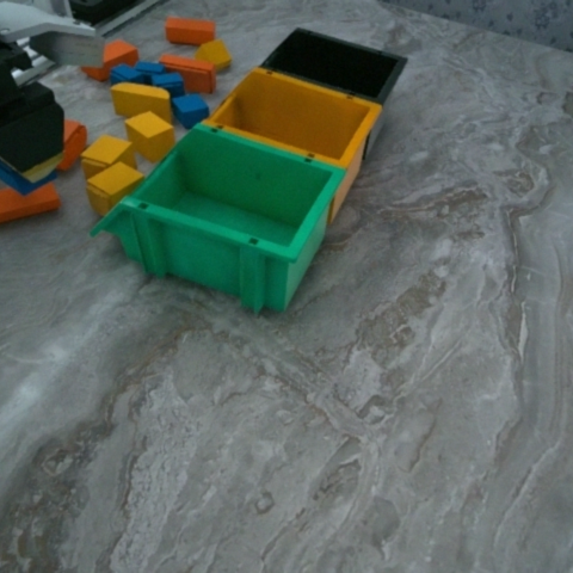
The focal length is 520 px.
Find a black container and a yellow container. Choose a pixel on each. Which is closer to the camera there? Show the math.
Black container: at (303, 60), depth ≈ 63.8 cm
Yellow container: at (344, 127), depth ≈ 54.7 cm
Depths: 54.7 < 63.8
Closer: yellow container
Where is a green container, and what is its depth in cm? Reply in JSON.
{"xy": [205, 193], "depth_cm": 50.8}
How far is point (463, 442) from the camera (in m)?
0.380
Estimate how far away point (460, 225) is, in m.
0.543
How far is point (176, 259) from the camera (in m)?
0.429
